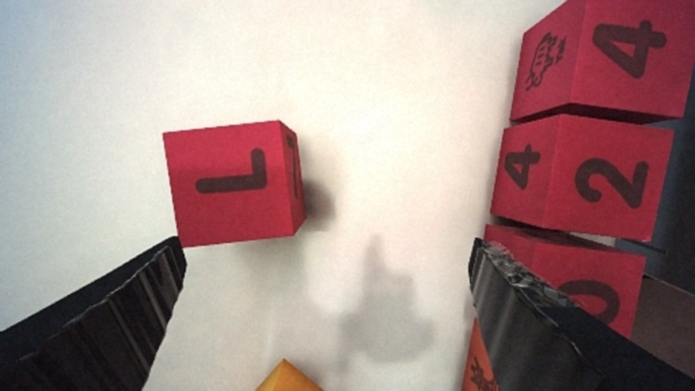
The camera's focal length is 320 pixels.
Prompt: What distance is the spot at (325, 296) from the camera at? Reply in plain English.
Response: By my estimate, the spot at (325, 296) is 19.1 cm from the camera.

Prompt: Tell me by how much the spot at (59, 15) is farther from the camera than the red letter block @ (223, 196). Reply in plain English.
Response: Seen from the camera, the spot at (59, 15) lies further off than the red letter block @ (223, 196) by about 4.1 cm.

Prompt: The spot at (340, 33) is how far from the camera? Reply in plain English.
Response: Measured from the camera, the spot at (340, 33) is 18.0 cm away.

